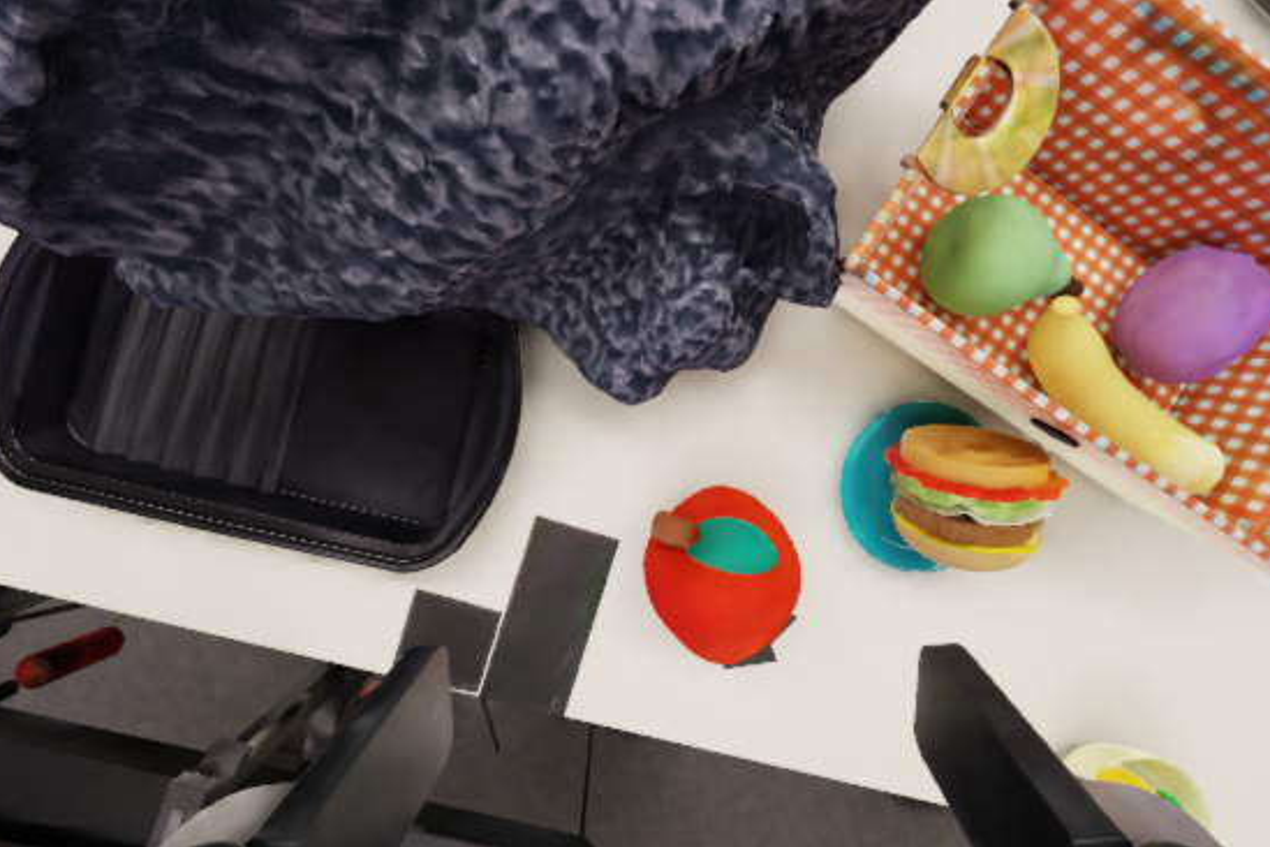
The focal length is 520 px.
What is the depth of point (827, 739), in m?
0.311
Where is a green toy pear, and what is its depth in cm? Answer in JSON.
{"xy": [1000, 230], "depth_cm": 25.2}
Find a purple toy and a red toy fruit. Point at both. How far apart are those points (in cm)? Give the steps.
Purple toy: at (1183, 336), depth ≈ 26.9 cm
Red toy fruit: at (709, 598), depth ≈ 23.1 cm
Offset across the image ≈ 27.5 cm
Depth offset = 26.9 - 23.1 = 3.8 cm
Straight-line distance = √(offset across the image² + depth offset²) = √(27.5² + 3.8²) = 27.8 cm
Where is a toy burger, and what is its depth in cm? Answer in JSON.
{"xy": [972, 477], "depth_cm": 23.9}
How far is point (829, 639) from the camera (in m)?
0.310
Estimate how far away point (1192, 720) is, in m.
0.328
